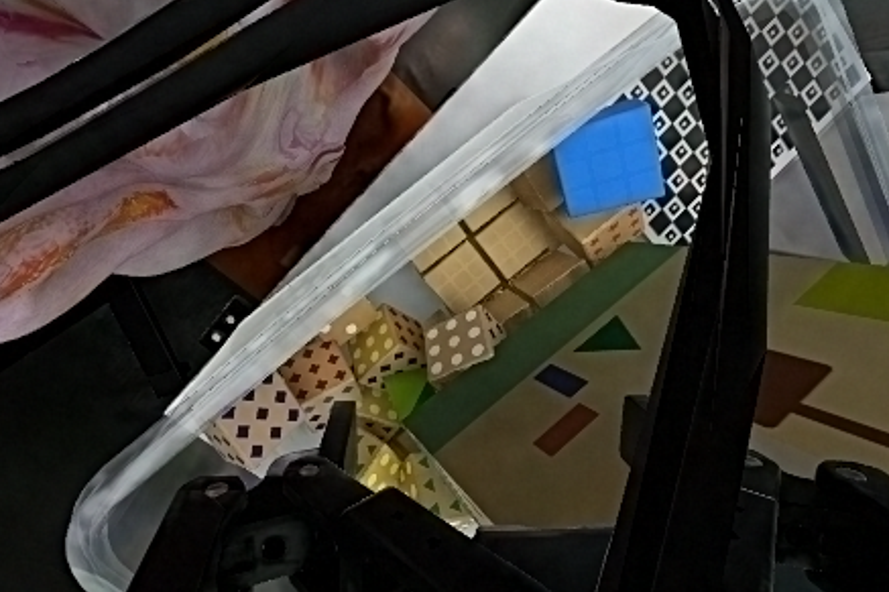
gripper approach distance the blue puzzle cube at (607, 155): 0.145m.
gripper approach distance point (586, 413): 0.077m.
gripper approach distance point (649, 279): 0.156m.
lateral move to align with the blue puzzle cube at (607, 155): Right by 0.102m.
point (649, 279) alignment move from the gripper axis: Right by 0.143m, up by 0.018m.
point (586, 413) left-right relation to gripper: Right.
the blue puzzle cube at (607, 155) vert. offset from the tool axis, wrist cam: Up by 0.098m.
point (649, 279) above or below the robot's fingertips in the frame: Above.
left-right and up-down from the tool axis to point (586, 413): Right by 0.072m, down by 0.040m.
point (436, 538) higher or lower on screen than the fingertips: Lower.
